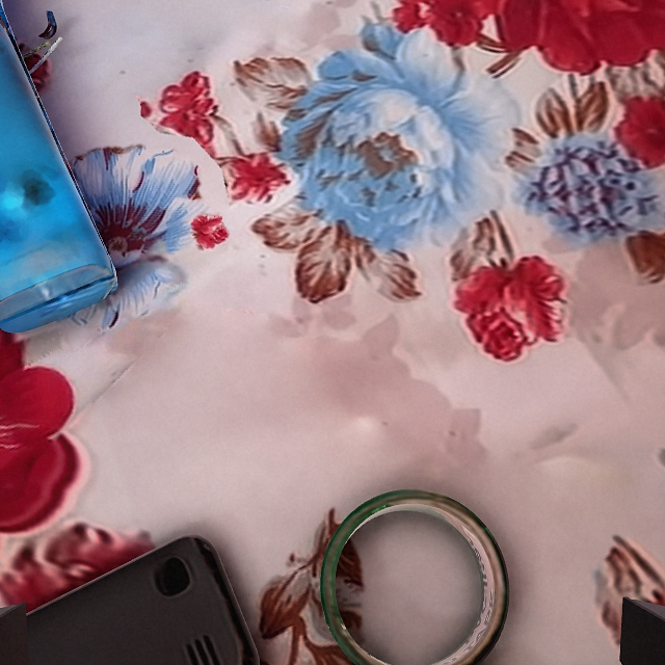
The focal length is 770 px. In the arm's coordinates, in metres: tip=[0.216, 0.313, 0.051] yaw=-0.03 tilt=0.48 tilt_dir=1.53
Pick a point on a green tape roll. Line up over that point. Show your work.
Green tape roll: at (499, 600)
Where the gripper would land: (319, 640)
Offset right in the picture ≈ 0.048 m
Offset up in the picture ≈ 0.009 m
Picture right, in the arm's axes = (cos(yaw), sin(yaw)) = (cos(-0.03), sin(-0.03)) = (1.000, -0.030)
Picture up, in the arm's axes = (-sin(yaw), cos(yaw)) = (0.030, 1.000)
Move = offset right * picture right + offset up * picture up = 0.048 * (1.000, -0.030) + 0.009 * (0.030, 1.000) = (0.048, 0.008) m
Goal = tip + move = (0.216, 0.313) + (0.048, 0.008) = (0.264, 0.321) m
Distance to move = sqrt(0.048^2 + 0.008^2) = 0.049 m
Lined up to begin with (within 0.02 m)? 0.049 >= 0.02, so no
